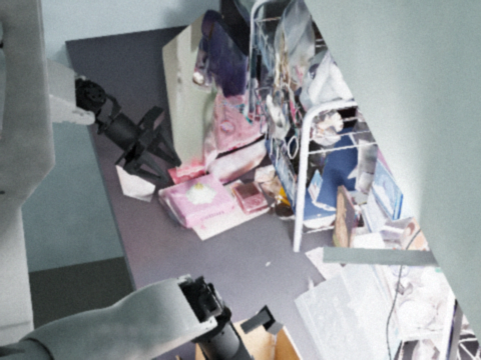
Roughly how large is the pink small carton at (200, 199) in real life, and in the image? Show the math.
Real size ≈ 12.9 cm
Opposite edges: (167, 211), (227, 191)
Size in pixels = √((227 - 167)² + (211 - 191)²) = 63 px
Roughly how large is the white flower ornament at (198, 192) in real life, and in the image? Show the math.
Real size ≈ 4.9 cm
Opposite edges: (192, 186), (209, 202)
Size in pixels = √((209 - 192)² + (202 - 186)²) = 23 px
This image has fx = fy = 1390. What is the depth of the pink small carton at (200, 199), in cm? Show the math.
Depth = focal length · real size / size in pixels = 1390 · 12.9 / 63 = 284.6 cm
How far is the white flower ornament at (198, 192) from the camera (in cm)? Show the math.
Depth = focal length · real size / size in pixels = 1390 · 4.9 / 23 = 296.1 cm
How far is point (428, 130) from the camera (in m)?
2.001
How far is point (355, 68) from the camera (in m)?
2.293
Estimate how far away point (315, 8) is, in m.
2.465
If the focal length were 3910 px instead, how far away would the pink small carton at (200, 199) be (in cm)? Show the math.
Depth = focal length · real size / size in pixels = 3910 · 12.9 / 63 = 800.6 cm
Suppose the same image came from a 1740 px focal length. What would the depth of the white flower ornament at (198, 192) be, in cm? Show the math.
Depth = focal length · real size / size in pixels = 1740 · 4.9 / 23 = 370.7 cm
